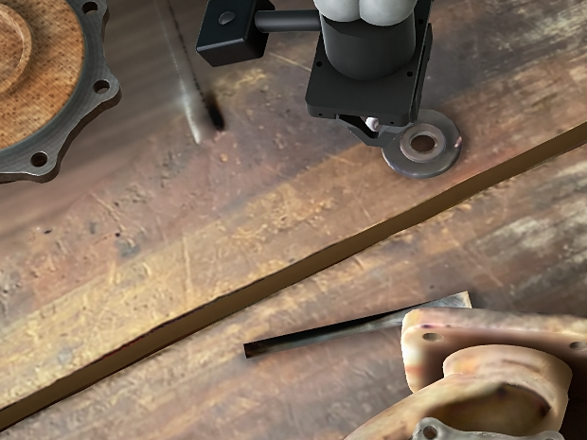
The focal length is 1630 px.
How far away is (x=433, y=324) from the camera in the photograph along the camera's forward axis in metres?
0.927

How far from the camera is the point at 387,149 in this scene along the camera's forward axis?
1.123m

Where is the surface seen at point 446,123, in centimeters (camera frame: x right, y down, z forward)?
(10.6, -6.7, 112.9)

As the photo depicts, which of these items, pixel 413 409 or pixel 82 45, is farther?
pixel 82 45

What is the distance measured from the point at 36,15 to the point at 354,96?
0.247 metres

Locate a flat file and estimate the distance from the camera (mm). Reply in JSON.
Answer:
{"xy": [250, 349], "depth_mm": 1056}

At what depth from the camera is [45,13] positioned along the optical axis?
1.111 metres

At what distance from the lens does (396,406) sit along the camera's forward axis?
0.944 metres

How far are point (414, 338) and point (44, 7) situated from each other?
36.3 centimetres

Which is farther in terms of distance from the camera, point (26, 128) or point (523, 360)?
point (26, 128)

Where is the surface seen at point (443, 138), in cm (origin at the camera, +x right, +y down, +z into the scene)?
(10.3, -5.6, 111.7)

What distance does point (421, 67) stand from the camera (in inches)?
40.61

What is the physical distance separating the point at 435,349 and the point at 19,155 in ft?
1.024

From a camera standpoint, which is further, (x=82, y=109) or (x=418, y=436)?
(x=82, y=109)

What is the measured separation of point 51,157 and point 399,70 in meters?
0.239

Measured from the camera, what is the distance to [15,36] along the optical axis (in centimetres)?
111.1

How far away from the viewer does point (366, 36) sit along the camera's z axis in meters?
0.966

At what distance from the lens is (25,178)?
3.522 ft
